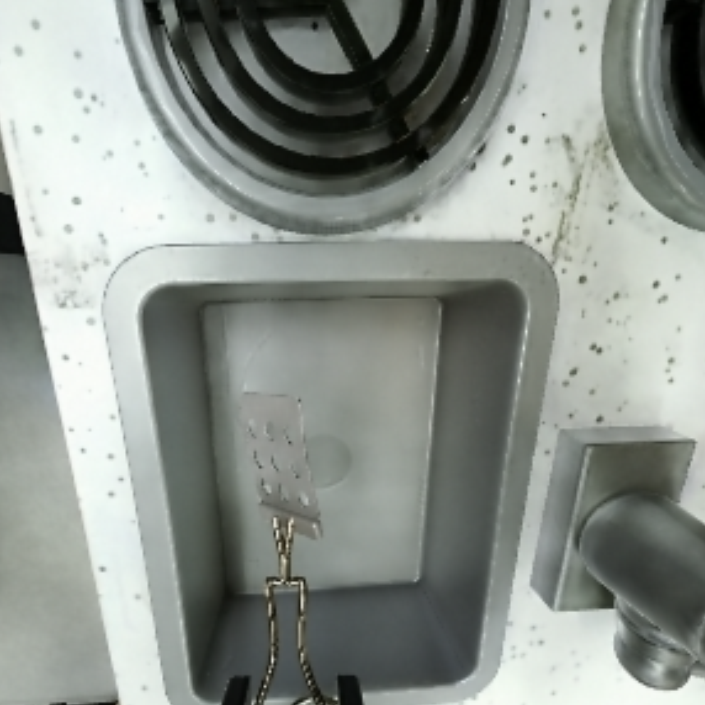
Pixel (20,390) lies at roughly 64 cm from the camera.
Pixel (158,52) and pixel (351,274) are 9 cm apart.
Pixel (442,629) sits 24 cm from the camera.
The range from the camera to pixel (158,52) is 12 cm.
The Euclidean distance from pixel (20,390) to pixel (442,629) measures 80 cm.
The camera is separated from pixel (92,590) by 73 cm.
